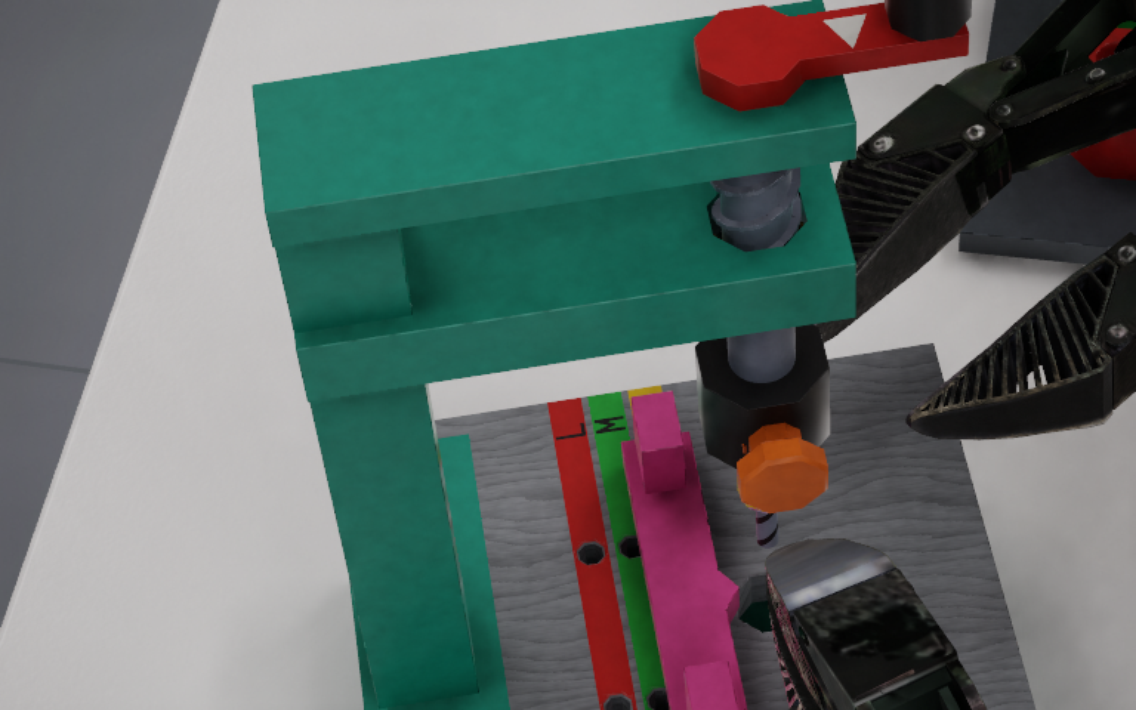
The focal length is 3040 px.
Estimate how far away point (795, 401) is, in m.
0.753
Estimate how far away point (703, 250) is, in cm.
71.4
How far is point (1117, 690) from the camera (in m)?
0.892
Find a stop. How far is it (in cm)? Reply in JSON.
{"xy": [712, 678], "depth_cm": 79.8}
